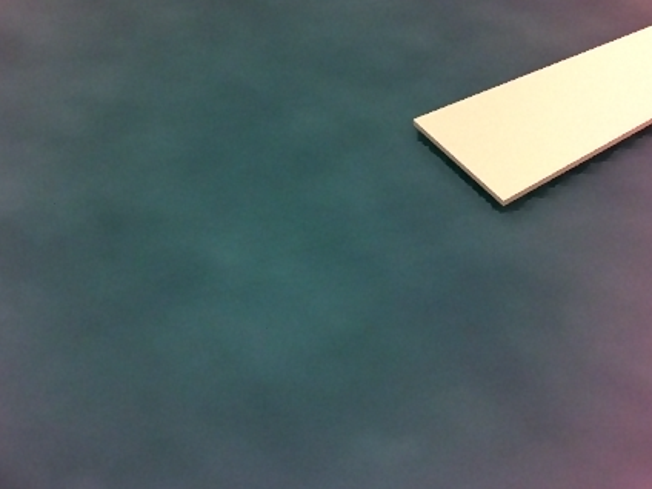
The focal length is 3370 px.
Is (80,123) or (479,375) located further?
(80,123)

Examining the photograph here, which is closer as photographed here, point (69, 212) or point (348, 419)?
point (348, 419)

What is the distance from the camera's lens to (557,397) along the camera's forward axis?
459 millimetres

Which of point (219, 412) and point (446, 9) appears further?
point (446, 9)

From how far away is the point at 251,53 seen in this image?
0.52 metres

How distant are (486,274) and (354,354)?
0.03 m

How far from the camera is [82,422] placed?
458mm

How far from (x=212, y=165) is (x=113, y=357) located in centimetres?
4.4

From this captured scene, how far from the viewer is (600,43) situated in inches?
20.43

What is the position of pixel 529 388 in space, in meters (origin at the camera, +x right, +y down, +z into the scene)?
(0.028, 0.020, 0.461)

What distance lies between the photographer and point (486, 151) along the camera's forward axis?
0.50m

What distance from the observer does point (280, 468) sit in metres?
0.45

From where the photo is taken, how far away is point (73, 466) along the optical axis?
45.2 centimetres

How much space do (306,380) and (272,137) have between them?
0.177 ft

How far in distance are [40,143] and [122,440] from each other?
0.07 m

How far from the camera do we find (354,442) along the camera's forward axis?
454 mm

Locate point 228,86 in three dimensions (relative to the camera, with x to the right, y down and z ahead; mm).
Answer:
(-15, -24, 514)
